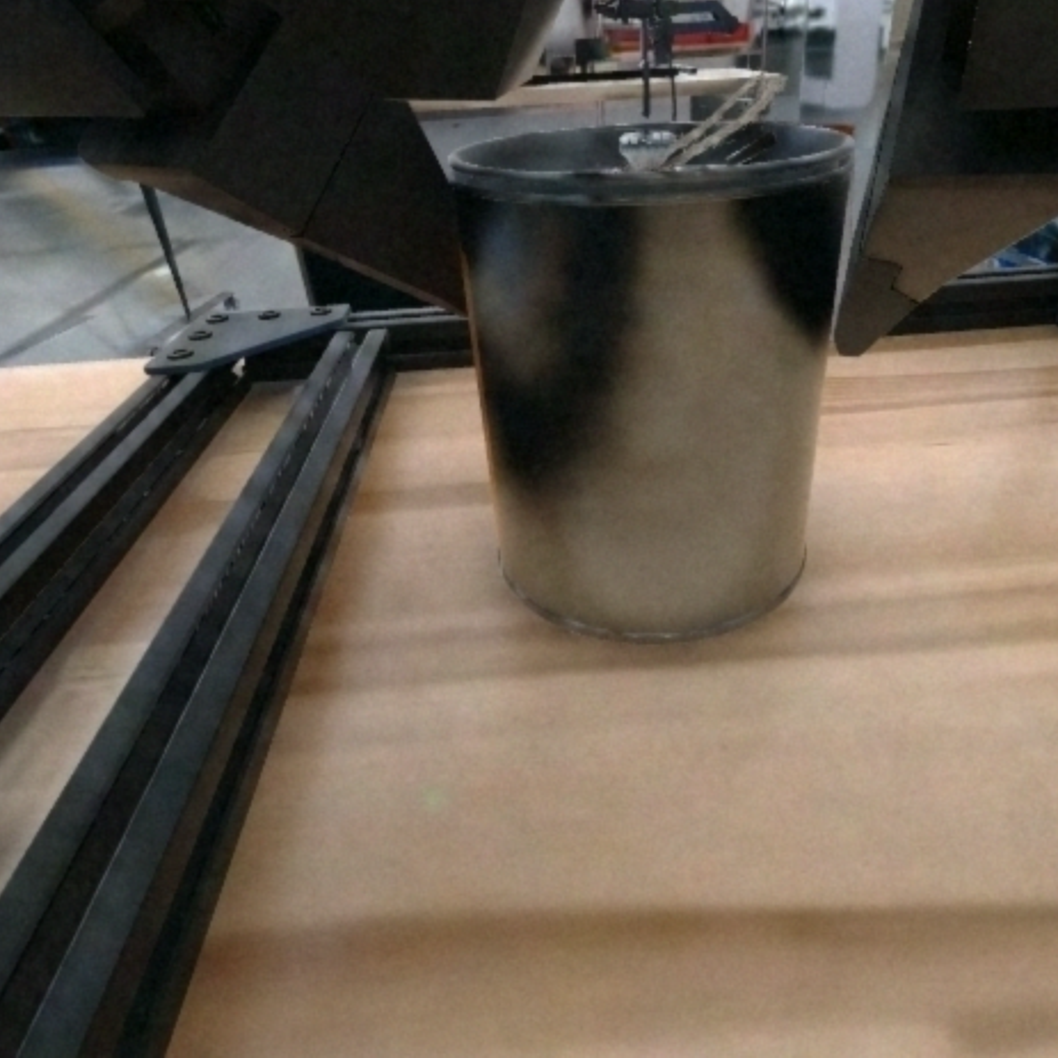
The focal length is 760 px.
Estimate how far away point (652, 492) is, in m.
0.142
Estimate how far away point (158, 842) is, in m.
0.104
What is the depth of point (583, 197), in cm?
11.7
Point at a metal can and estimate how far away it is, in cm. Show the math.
Pixel: (627, 531)
Opposite edges: (480, 410), (822, 396)
Apparent size = sqrt((822 - 480)^2 + (410 - 396)^2) = 342 px
Real size: about 6.8 cm
Distance from the camera = focal length * real size / apparent size = 760 * 6.8 / 342 = 15.1 cm
